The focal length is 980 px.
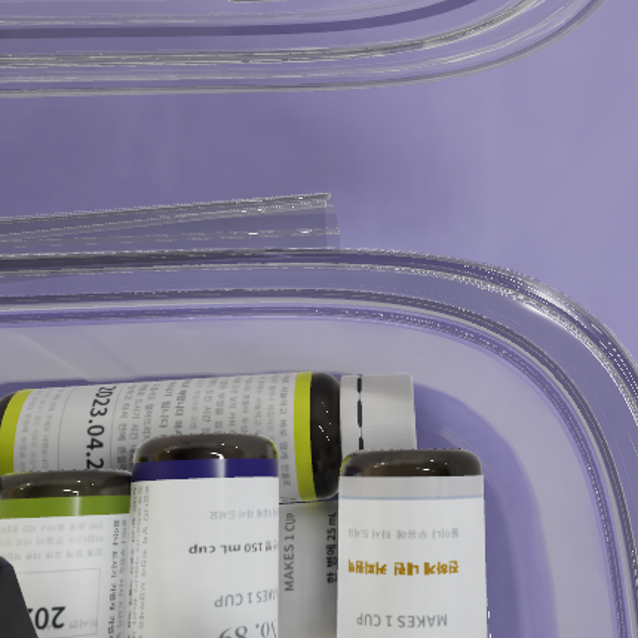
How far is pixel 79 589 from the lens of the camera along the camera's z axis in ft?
0.517

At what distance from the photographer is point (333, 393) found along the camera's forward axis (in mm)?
183

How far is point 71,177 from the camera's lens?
8.61 inches

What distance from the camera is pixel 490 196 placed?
0.209 m

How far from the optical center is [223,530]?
0.156 metres

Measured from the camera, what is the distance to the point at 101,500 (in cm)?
16.1

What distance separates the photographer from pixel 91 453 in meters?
0.181

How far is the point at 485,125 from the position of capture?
0.212 metres
